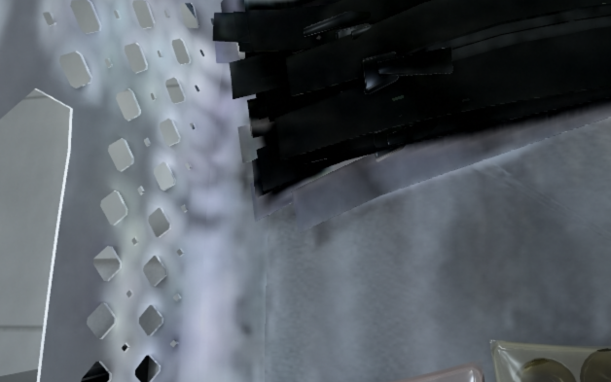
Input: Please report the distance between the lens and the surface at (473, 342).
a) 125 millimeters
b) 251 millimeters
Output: a
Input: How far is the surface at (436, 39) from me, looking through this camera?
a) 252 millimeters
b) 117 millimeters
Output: b
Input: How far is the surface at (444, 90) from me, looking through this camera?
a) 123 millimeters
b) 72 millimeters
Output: a
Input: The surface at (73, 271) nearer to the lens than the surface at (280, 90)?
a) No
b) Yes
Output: b
